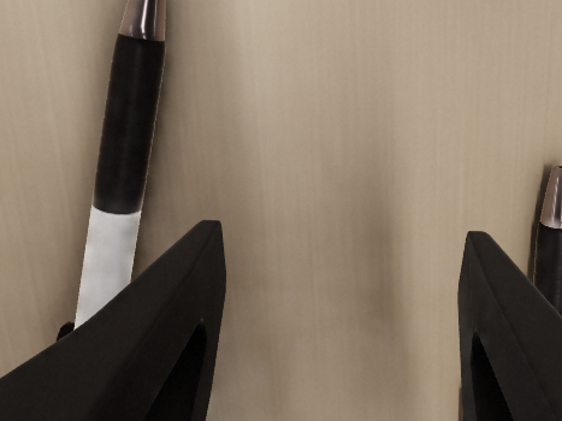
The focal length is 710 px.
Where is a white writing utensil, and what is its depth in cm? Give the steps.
Position in the image: (134, 60)
Edge pixels: (93, 187), (142, 197)
Span in the image = √((142 − 93)² + (197 − 187)²) = 50 px
Physical span ≈ 1.0 cm
Depth = focal length × physical span / span in the image = 710 × 1.0 / 50 = 14.2 cm
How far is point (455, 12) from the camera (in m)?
0.175
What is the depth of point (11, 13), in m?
0.151
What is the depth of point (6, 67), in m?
0.153
